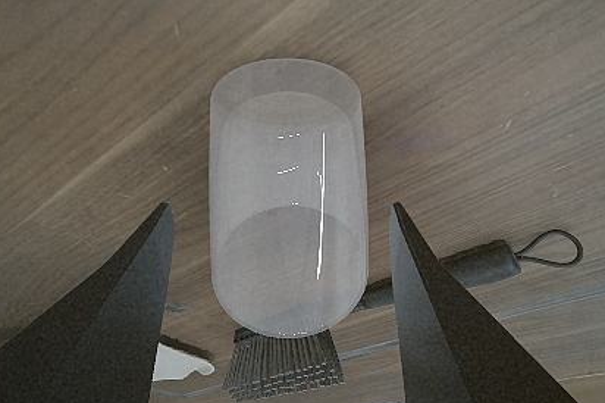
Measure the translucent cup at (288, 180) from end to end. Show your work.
True size: about 12.2 cm
Edges: (288, 58), (288, 337)
Size in the image = 337 - 58 = 279 px
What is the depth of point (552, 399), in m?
0.07
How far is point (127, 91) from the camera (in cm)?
17.6
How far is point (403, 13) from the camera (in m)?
0.15
